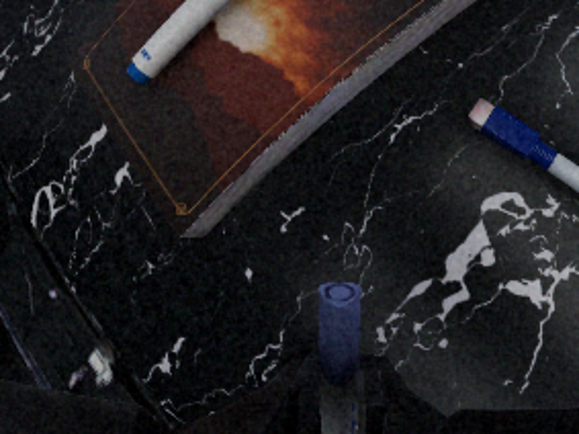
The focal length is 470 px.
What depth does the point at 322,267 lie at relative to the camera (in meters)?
0.216

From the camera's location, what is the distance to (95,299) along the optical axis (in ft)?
0.866

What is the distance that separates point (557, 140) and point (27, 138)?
1.054 ft

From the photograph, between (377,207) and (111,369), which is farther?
(111,369)

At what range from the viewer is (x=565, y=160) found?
0.171 metres

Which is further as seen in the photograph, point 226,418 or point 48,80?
point 48,80

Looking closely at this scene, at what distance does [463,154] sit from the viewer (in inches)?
7.70

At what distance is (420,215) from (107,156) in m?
0.181

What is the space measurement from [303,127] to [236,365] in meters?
0.122

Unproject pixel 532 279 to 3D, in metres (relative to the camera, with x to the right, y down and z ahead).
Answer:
(0.106, 0.025, 0.182)

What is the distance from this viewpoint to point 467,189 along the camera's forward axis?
0.194 metres

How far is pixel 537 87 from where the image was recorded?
185 millimetres

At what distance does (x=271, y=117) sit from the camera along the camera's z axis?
0.201 metres

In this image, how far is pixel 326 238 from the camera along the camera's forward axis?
0.216 metres

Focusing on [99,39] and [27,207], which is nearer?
[99,39]

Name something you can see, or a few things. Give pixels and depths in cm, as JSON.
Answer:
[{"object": "blue marker cap", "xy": [485, 113], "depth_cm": 18.2}]

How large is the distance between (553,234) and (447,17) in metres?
0.110

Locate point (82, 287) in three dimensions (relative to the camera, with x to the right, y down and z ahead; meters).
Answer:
(-0.128, 0.039, 0.268)
